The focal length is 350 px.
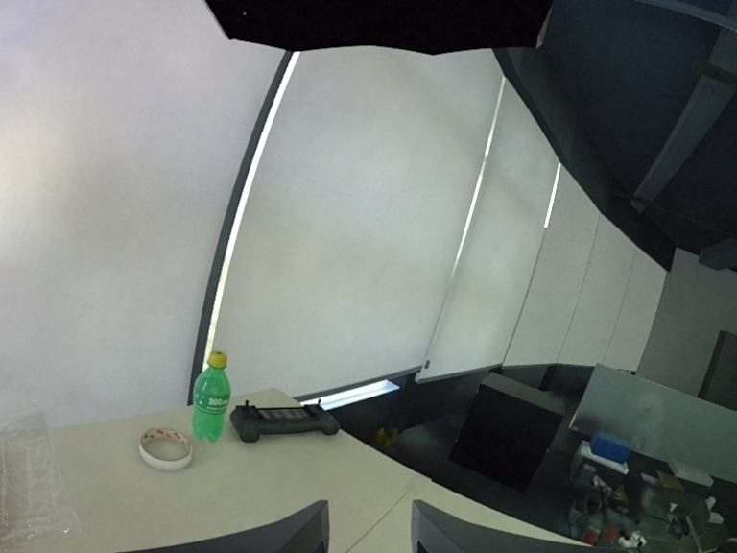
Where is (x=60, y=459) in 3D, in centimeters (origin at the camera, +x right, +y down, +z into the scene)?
(-42.3, 25.1, 29.8)

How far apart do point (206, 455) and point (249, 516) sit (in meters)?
0.139

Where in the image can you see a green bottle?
[214,401]

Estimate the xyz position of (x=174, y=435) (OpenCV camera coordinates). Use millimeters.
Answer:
(-316, 258, 465)

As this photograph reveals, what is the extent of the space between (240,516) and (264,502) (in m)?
0.050

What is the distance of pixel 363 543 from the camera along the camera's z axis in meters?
0.383

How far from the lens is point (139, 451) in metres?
0.402

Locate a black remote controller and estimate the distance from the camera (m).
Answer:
[263,422], 0.570 m

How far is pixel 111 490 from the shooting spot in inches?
12.02

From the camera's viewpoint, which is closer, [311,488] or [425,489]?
[311,488]

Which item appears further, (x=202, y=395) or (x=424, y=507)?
(x=202, y=395)

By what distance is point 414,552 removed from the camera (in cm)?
7.9

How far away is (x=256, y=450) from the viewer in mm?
528

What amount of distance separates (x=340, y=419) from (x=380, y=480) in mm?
1152

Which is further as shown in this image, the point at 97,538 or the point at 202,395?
the point at 202,395

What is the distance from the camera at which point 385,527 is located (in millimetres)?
427

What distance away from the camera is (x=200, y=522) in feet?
1.077

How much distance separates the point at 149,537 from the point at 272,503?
0.189 meters

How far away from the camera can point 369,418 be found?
6.150ft
